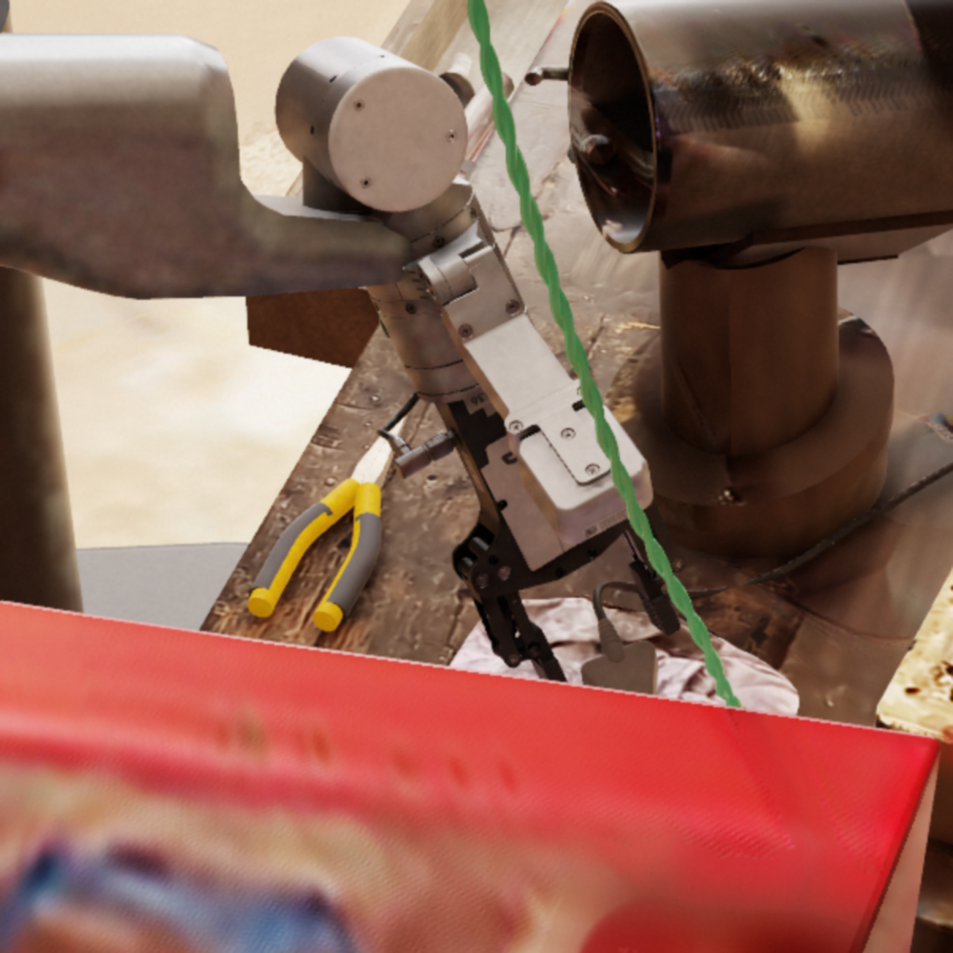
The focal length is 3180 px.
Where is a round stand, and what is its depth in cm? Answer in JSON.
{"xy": [749, 386], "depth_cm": 149.5}
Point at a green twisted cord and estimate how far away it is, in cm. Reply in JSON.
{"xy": [490, 65], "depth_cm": 71.8}
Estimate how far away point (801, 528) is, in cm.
151.6
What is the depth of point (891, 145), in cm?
141.6
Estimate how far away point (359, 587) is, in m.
1.488
